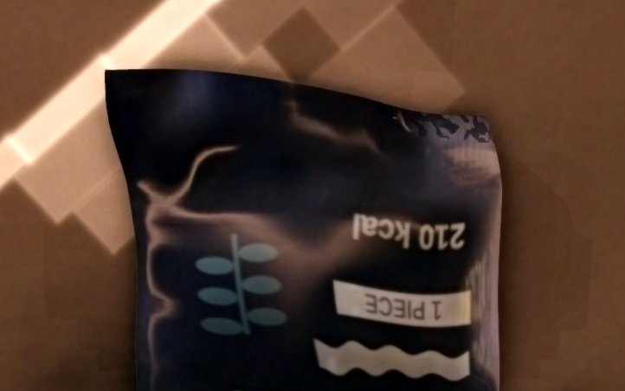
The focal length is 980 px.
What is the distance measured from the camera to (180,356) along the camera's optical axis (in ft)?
0.541

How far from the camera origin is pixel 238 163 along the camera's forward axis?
0.163 meters

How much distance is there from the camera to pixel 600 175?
6.81 inches

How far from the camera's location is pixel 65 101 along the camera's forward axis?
172 mm

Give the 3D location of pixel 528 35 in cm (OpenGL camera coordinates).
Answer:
(3.8, 2.8, -16.9)

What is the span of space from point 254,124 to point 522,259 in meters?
0.054

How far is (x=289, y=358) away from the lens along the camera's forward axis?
0.541ft

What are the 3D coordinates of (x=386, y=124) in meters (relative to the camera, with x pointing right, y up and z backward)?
(0.013, 0.012, -0.168)

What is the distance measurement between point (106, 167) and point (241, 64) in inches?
1.19

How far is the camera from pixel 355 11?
16.9cm

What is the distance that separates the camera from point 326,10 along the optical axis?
169 mm

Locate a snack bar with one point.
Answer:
(250,333)

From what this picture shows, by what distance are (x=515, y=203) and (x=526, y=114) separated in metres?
0.016

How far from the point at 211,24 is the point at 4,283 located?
0.195 feet

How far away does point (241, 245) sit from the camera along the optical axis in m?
0.162
